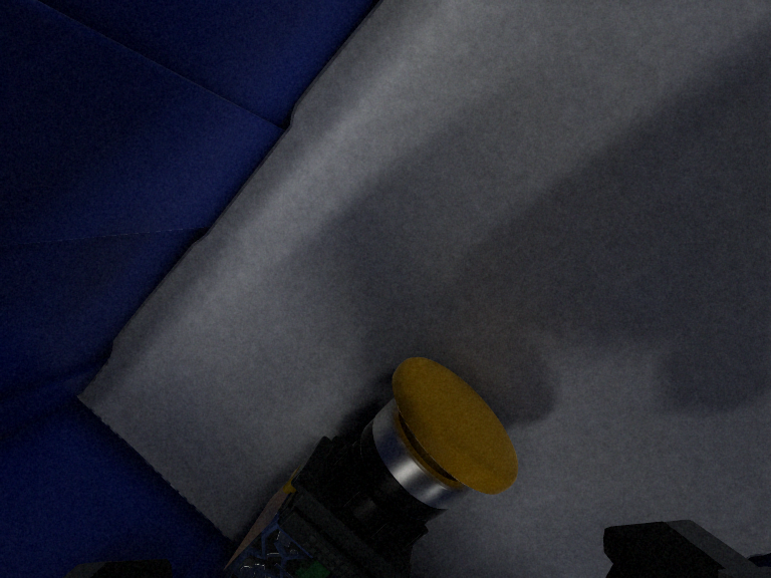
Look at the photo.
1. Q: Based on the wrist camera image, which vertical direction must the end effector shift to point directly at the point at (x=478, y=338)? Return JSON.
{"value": "up"}
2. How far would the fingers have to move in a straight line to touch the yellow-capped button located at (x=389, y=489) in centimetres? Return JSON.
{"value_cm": 2.4}
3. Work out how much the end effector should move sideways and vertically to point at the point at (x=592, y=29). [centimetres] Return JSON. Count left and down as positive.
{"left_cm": -5.1, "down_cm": -11.8}
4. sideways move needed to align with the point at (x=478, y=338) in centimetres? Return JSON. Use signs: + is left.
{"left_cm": -2.6}
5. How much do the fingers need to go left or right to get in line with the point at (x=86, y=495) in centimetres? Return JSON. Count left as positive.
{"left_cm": 8.9}
